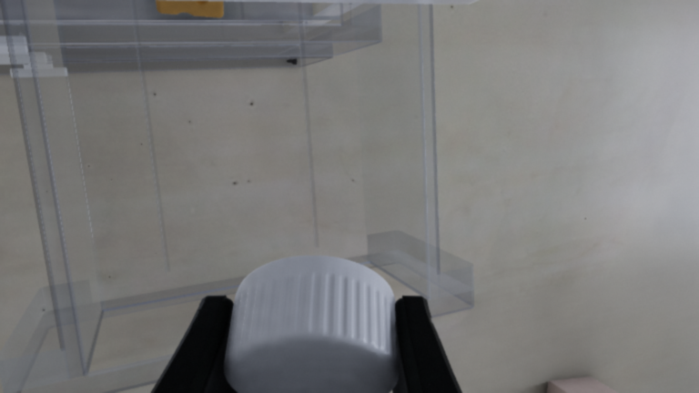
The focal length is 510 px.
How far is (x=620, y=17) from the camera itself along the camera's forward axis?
501mm

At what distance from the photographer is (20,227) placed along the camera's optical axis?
1.104 ft

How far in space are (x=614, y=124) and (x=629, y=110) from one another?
0.02m

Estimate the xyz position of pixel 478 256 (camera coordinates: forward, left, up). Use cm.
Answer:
(47.8, -12.1, -5.7)

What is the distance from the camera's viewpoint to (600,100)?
50.6 centimetres

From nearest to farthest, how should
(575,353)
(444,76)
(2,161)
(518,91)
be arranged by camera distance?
(2,161) < (444,76) < (518,91) < (575,353)

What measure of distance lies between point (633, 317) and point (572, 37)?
31.8cm

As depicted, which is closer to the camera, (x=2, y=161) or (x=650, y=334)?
(x=2, y=161)

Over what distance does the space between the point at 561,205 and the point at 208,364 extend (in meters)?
0.48

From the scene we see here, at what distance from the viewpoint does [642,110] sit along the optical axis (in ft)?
1.74

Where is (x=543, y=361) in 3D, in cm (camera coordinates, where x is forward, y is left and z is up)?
(52.9, -20.3, -17.2)

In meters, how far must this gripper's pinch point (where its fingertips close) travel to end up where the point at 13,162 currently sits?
0.30

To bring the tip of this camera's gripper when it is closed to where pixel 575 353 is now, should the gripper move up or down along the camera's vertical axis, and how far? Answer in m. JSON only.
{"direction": "down", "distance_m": 0.140}

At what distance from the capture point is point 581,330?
54.3 cm

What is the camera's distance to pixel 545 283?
0.51 metres

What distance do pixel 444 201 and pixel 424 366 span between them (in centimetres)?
37.1

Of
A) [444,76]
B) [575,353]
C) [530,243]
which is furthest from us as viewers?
[575,353]

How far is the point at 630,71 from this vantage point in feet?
1.69

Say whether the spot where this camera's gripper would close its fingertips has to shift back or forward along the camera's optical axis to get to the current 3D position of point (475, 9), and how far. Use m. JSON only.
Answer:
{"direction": "forward", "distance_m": 0.324}

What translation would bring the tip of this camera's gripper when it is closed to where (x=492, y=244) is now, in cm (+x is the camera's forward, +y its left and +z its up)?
(36.8, -14.4, -1.7)

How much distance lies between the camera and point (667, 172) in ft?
1.83

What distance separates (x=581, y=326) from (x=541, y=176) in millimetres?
176

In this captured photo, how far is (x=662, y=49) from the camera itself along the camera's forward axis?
52.7 cm

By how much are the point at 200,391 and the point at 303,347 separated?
0.02 m

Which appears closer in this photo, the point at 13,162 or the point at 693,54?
the point at 13,162

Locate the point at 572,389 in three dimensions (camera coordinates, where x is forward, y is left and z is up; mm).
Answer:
(520, -228, -198)

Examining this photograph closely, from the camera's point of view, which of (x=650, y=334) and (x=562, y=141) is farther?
(x=650, y=334)
